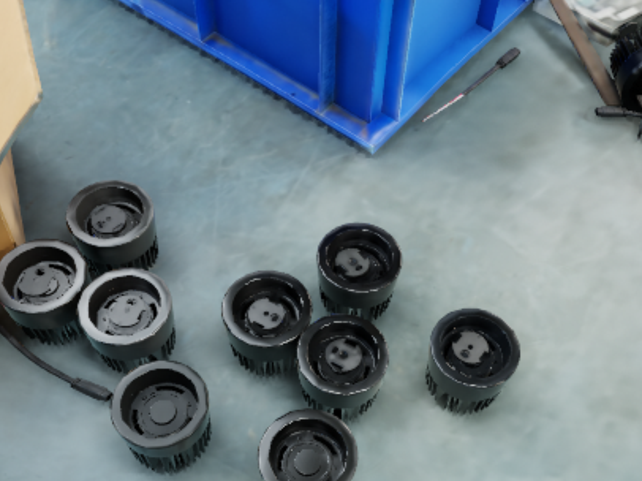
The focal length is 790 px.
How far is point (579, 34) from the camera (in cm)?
74.5
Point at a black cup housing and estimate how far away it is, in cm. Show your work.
Position in the image: (119, 282)
Edge pixels: (85, 334), (172, 302)
Span in the image = sqrt((172 - 85)^2 + (334 - 302)^2) = 93 px
Real span ≈ 5.7 cm
Depth = focal length * real span / span in the image = 790 * 5.7 / 93 = 48.4 cm
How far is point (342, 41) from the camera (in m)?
0.620
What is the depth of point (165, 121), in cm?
67.6
